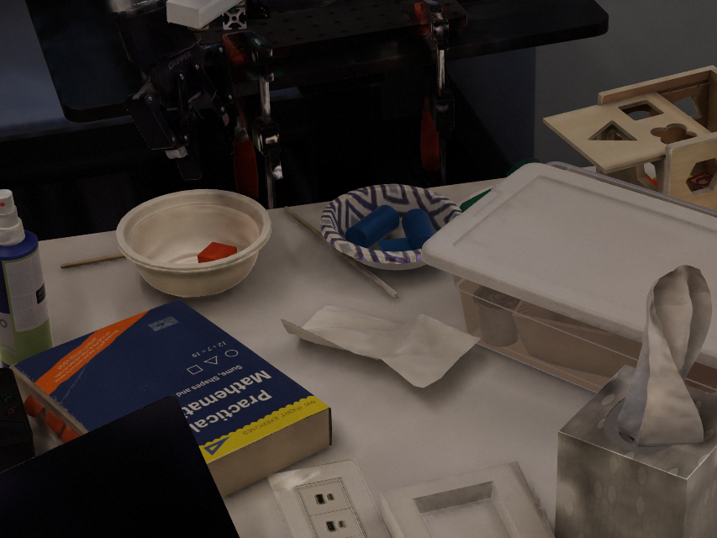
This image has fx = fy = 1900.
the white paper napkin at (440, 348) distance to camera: 177 cm.
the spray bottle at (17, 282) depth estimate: 173 cm.
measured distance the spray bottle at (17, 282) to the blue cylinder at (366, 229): 38 cm.
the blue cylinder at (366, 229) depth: 194 cm.
